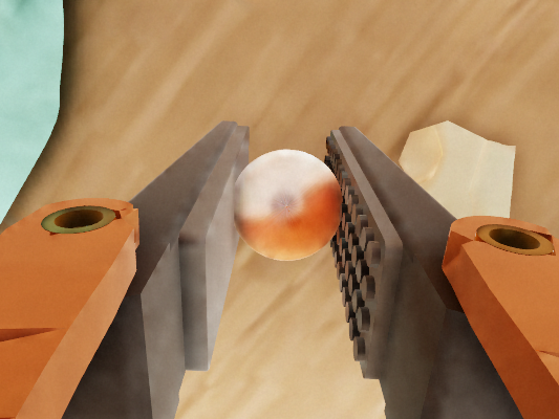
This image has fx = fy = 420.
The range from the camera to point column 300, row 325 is 17.4 cm.
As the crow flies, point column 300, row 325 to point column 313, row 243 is 10.5 cm.
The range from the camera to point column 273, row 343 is 17.5 cm.
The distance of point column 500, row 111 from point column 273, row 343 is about 12.9 cm.
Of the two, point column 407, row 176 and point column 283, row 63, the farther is point column 283, row 63.
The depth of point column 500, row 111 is 16.3 cm.
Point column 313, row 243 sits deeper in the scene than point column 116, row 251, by 4.7 cm.
